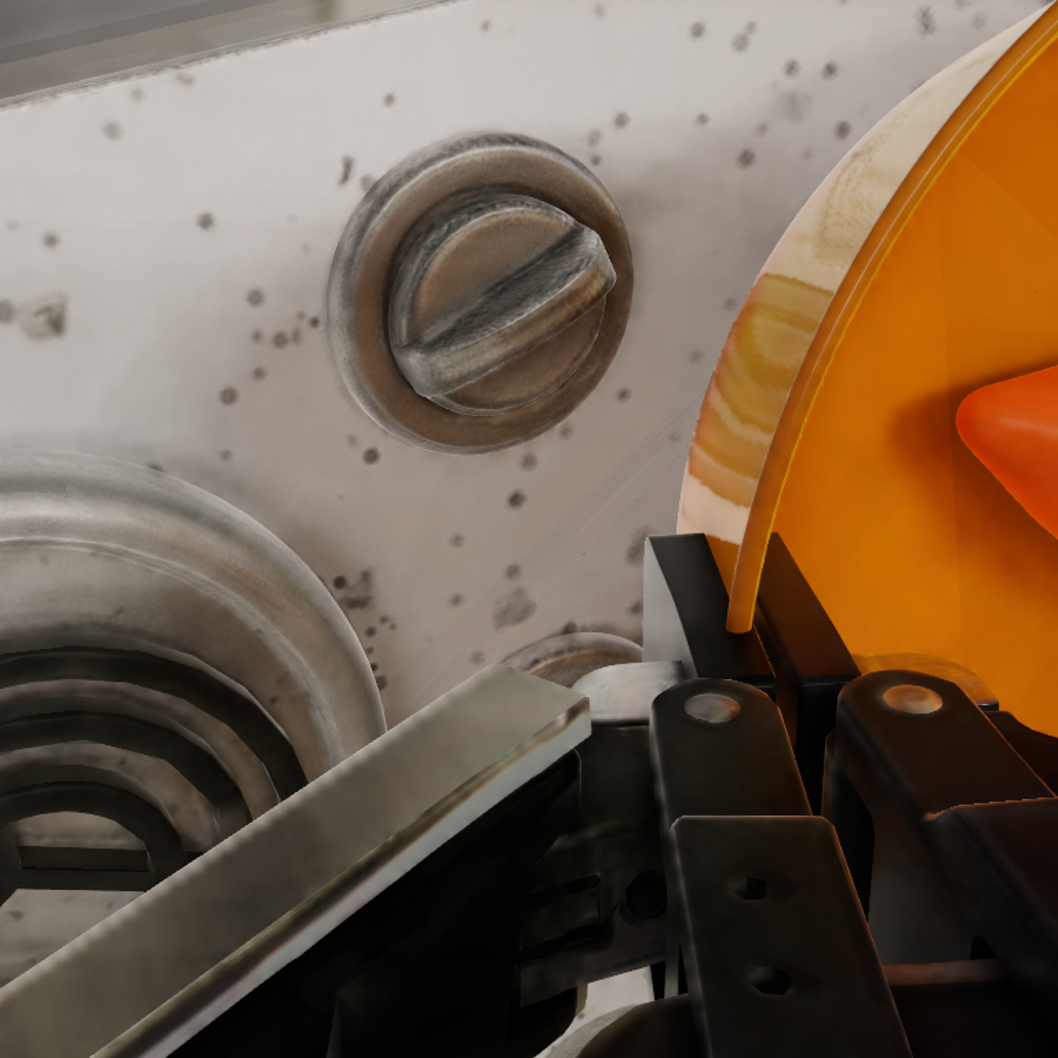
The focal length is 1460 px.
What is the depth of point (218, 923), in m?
0.094
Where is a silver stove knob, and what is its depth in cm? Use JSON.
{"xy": [480, 329], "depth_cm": 22.6}
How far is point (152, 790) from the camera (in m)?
0.246
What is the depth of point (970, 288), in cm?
19.0
